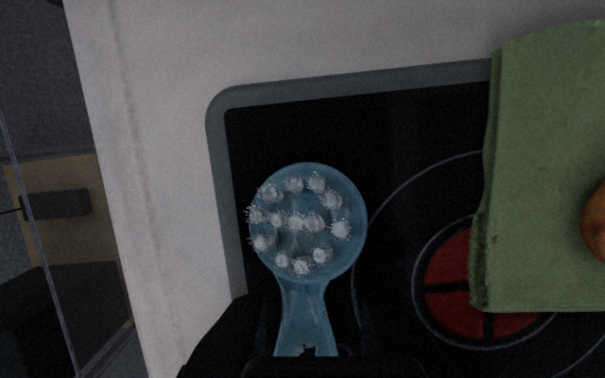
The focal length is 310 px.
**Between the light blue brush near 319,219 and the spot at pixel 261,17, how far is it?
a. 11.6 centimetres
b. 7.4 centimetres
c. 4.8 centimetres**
b

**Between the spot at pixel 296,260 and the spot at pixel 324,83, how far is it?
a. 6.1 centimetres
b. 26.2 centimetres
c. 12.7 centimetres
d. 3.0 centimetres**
a

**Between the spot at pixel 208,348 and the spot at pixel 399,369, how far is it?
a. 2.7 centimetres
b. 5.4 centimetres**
b

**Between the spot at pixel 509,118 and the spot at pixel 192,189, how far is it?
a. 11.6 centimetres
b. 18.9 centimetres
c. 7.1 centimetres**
a

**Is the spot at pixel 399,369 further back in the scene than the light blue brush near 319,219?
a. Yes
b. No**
b

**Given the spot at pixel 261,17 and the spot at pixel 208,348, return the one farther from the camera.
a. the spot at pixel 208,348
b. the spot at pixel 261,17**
b

